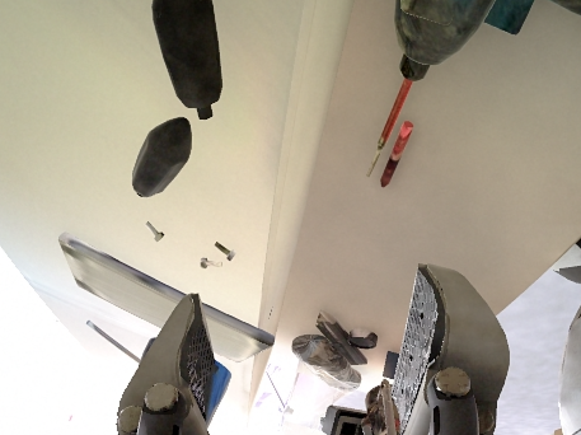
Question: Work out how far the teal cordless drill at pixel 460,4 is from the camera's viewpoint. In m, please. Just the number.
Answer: 0.166

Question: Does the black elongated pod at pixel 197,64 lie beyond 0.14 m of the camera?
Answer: nope

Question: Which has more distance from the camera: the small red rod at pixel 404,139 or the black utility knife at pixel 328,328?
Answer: black utility knife

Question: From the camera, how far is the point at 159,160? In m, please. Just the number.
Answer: 0.144

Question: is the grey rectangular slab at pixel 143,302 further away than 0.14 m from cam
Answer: yep

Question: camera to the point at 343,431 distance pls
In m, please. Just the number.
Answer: 0.380

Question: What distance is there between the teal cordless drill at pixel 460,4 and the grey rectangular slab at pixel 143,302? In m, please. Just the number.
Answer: 0.285

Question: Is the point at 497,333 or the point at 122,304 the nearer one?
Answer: point at 497,333

